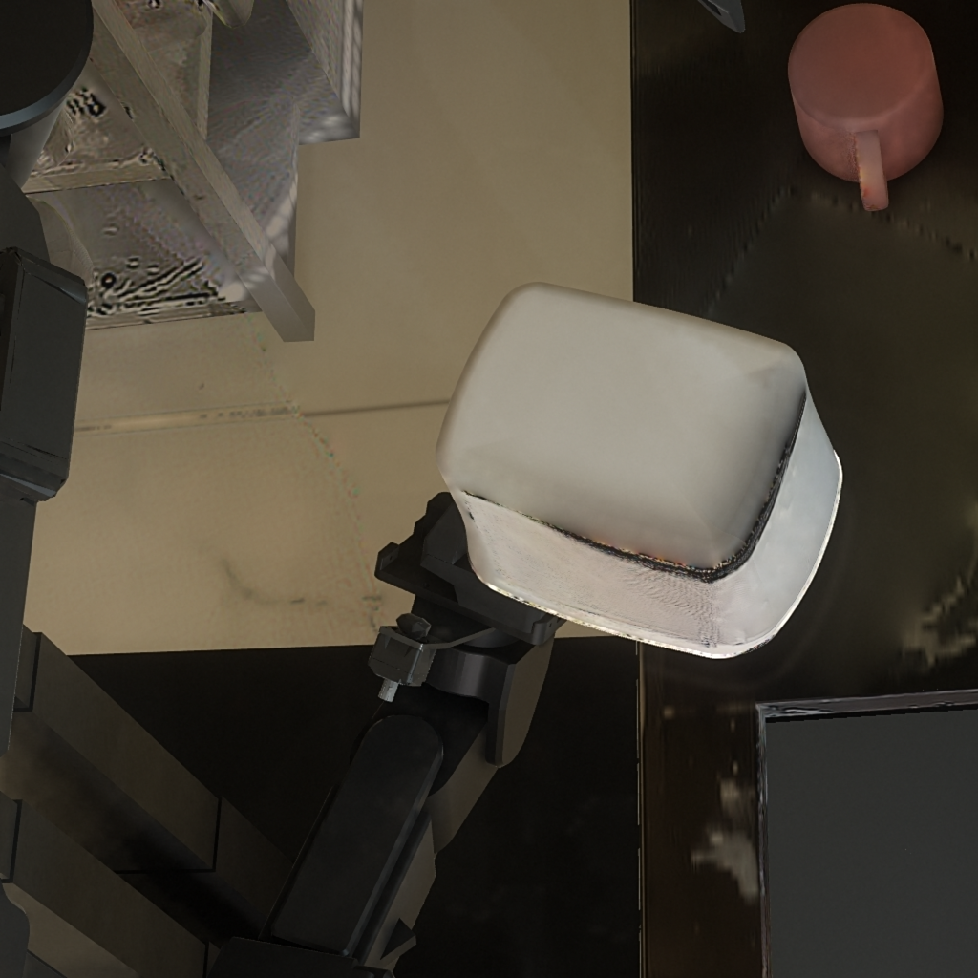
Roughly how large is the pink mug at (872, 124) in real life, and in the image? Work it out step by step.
Actual size ≈ 10.3 cm
Edges: (847, 4), (888, 194)
Size in pixels = √((888 − 847)² + (194 − 4)²) = 194 px
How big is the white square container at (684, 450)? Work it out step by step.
Actual size ≈ 20.5 cm
Edges: (445, 415), (832, 526)
Size in pixels = √((832 − 445)² + (526 − 415)²) = 403 px
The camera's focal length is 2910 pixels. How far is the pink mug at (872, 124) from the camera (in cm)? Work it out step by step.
Depth = focal length × actual size ÷ size in pixels = 2910 × 10.3 ÷ 194 = 154.5 cm
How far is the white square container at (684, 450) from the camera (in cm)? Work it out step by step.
Depth = focal length × actual size ÷ size in pixels = 2910 × 20.5 ÷ 403 = 148.0 cm
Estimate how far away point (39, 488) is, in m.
1.09
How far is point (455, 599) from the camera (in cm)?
153.8
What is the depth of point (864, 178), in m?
1.52
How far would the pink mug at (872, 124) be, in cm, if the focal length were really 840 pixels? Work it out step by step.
Depth = focal length × actual size ÷ size in pixels = 840 × 10.3 ÷ 194 = 44.6 cm
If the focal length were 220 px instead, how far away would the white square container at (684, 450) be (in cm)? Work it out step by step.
Depth = focal length × actual size ÷ size in pixels = 220 × 20.5 ÷ 403 = 11.2 cm
